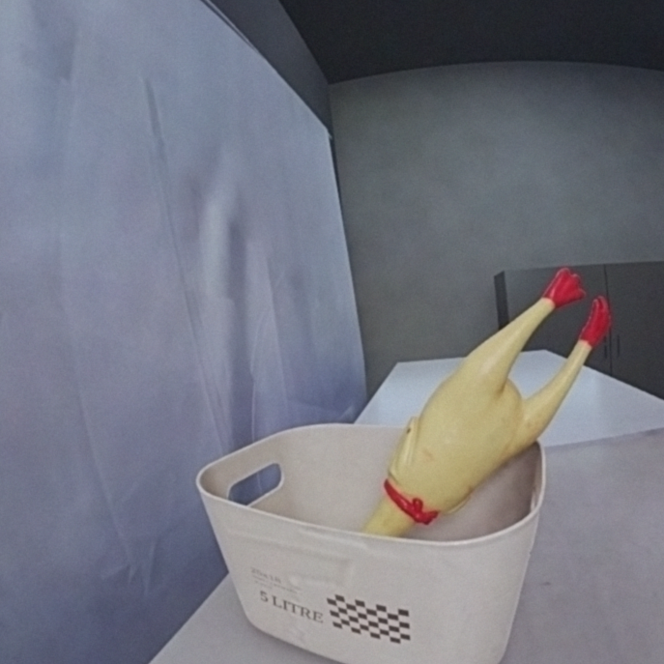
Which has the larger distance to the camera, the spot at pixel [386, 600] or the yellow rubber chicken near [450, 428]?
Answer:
The yellow rubber chicken near [450, 428].
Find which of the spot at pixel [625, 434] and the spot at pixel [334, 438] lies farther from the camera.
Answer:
The spot at pixel [625, 434].
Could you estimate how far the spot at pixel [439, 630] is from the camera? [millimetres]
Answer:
Around 158mm.
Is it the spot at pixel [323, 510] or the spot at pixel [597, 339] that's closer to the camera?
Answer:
The spot at pixel [597, 339].
